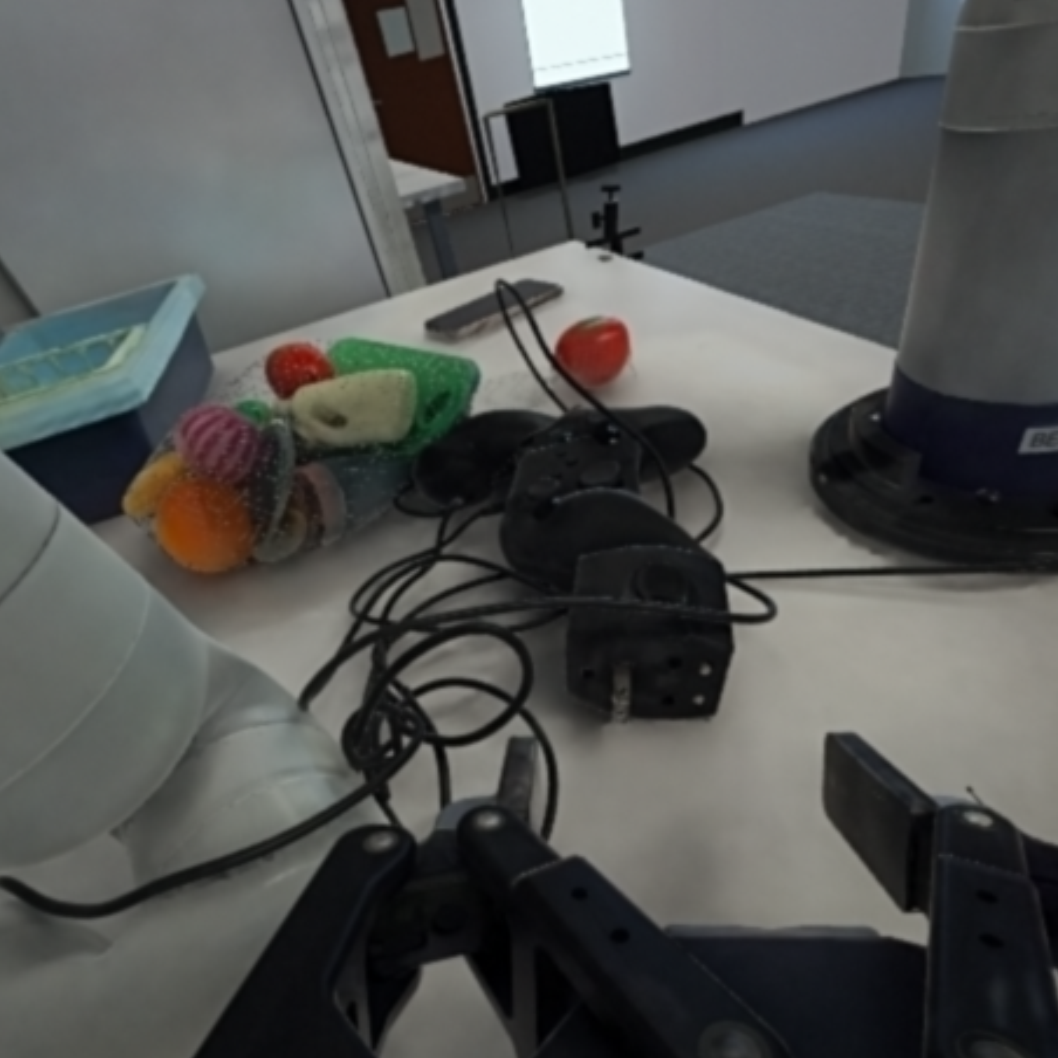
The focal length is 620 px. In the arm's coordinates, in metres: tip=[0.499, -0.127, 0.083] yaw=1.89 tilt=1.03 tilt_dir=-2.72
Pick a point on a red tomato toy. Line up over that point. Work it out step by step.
Red tomato toy: pixel (602, 354)
Spot straight below the gripper: (683, 869)
Gap right in the image ≈ 0.003 m
Gap up in the image ≈ 0.366 m
Image right, in the arm's axes = (cos(yaw), sin(yaw)) = (cos(1.89), sin(1.89)) = (-0.314, 0.949)
Image up, in the arm's axes = (-sin(yaw), cos(yaw)) = (-0.949, -0.314)
Move = gap right × image right + gap up × image up = 0.003 × (-0.314, 0.949) + 0.366 × (-0.949, -0.314) = (-0.348, -0.112) m
Target = tip + move = (0.499, -0.127) + (-0.348, -0.112) = (0.151, -0.239) m
Distance to move = √((-0.348)² + (-0.112)²) = 0.366 m
Already lined up (within 0.02 m)? 0.366 ≥ 0.02, so no
